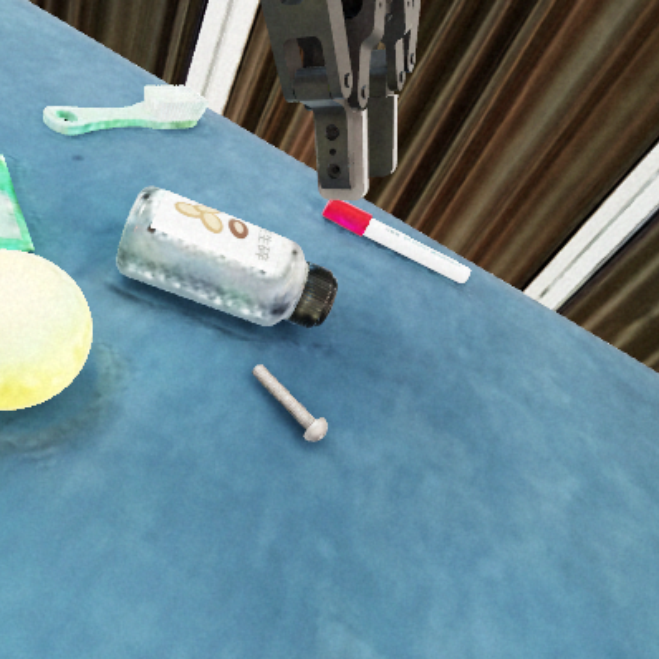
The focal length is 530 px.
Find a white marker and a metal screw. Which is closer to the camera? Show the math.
White marker: pixel (401, 240), depth ≈ 47.0 cm
Metal screw: pixel (275, 386), depth ≈ 29.7 cm
Compare the depths: 29.7 < 47.0
Closer: metal screw
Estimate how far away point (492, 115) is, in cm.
64.2
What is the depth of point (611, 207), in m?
0.653
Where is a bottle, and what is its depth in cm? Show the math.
Position in the image: (206, 239)
Endpoints: (124, 225), (302, 290)
Apparent size = √((302 − 124)² + (290 − 225)²) = 189 px
True size ≈ 10.8 cm
Depth = focal length × true size ÷ apparent size = 530 × 10.8 ÷ 189 = 30.3 cm
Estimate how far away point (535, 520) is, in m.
0.312
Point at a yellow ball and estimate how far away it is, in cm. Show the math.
Position in the image: (25, 320)
Endpoints: (3, 250), (3, 410)
Apparent size = 410 − 250 = 160 px
True size ≈ 6.4 cm
Depth = focal length × true size ÷ apparent size = 530 × 6.4 ÷ 160 = 21.2 cm
